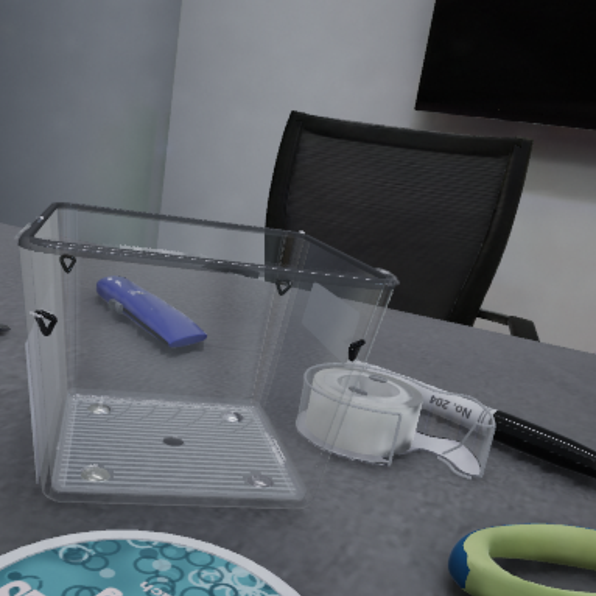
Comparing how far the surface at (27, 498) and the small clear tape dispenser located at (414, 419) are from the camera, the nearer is the surface at (27, 498).
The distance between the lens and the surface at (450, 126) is 1677 millimetres.
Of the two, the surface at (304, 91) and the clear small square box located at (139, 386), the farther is the surface at (304, 91).
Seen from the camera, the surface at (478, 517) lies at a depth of 222 millimetres.
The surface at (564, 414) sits 353 millimetres from the camera.
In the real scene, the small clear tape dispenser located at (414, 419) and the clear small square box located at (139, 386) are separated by 128 millimetres, point to point.
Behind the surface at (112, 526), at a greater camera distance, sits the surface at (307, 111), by 1613 millimetres.
